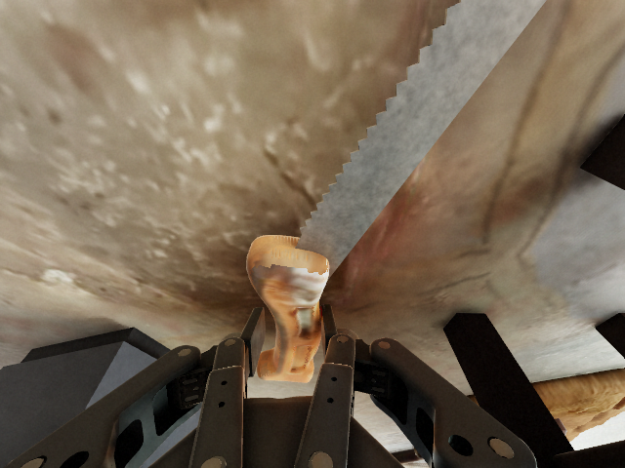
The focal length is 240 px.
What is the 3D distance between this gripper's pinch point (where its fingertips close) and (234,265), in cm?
5.4

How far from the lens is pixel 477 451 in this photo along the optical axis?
6.2 cm

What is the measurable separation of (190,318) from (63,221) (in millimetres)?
112

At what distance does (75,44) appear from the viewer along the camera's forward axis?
8.6 centimetres

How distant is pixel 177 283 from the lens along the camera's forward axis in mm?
175

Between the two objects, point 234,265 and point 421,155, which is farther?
point 234,265

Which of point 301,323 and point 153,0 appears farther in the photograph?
point 301,323

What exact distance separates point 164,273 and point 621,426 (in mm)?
1064

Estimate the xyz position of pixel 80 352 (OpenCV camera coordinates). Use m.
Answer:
(-0.194, 0.099, 0.199)

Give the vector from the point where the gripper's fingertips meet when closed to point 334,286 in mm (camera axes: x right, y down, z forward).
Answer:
(30, -17, 25)

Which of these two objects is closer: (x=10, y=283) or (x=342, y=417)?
(x=342, y=417)

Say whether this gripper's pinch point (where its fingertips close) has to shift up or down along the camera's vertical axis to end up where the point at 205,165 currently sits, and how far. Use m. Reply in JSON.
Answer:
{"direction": "up", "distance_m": 0.091}

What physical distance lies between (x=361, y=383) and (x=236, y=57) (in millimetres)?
144

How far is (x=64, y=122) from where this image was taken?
10.3 cm

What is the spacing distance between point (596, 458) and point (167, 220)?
25.7 cm

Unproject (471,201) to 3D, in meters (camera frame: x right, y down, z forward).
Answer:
(0.091, -0.019, 0.137)

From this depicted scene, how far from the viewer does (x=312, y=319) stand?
14.3 cm

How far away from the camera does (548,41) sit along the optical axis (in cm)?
9.0

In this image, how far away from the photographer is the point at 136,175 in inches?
4.70

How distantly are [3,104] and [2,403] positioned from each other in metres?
0.233

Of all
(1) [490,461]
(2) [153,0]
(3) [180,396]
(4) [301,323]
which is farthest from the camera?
(4) [301,323]

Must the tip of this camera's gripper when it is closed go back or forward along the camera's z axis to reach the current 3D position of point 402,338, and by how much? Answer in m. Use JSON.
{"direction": "forward", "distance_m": 0.085}

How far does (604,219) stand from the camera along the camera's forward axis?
0.489 feet

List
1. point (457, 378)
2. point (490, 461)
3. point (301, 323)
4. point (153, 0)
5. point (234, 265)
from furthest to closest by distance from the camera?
1. point (457, 378)
2. point (234, 265)
3. point (301, 323)
4. point (153, 0)
5. point (490, 461)

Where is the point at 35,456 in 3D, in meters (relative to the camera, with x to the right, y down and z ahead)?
(-0.073, 0.059, 0.063)

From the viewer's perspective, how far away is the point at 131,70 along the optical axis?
3.61 inches

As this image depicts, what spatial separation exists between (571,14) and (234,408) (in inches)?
6.95
